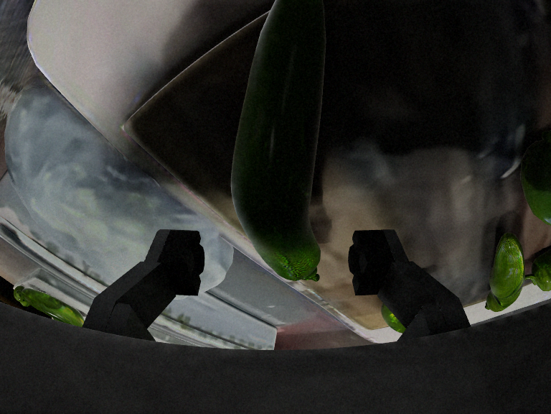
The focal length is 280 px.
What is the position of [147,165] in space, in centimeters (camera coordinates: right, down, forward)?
(-8.1, -2.6, 16.1)

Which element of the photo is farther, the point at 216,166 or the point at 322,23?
the point at 216,166

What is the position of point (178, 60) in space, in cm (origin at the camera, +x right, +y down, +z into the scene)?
(-4.6, -6.9, 11.3)

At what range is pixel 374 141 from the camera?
0.126 m

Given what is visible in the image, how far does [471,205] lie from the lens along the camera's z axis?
153mm

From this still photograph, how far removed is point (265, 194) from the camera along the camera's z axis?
0.106 m

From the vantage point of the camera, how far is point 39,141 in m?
0.134

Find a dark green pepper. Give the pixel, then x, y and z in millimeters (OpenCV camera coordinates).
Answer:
(275, 219), at (0, 5, 114)

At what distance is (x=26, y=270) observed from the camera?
1.039 ft

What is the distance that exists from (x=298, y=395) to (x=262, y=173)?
0.075m

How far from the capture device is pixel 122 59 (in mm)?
110

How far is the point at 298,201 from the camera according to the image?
0.112 meters

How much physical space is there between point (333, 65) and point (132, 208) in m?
0.146

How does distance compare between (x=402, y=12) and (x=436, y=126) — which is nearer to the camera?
(x=402, y=12)

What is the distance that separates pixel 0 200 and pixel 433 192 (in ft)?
1.396

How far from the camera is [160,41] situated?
105 mm

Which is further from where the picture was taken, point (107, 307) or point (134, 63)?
point (134, 63)

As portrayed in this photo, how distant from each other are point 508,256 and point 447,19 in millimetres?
160
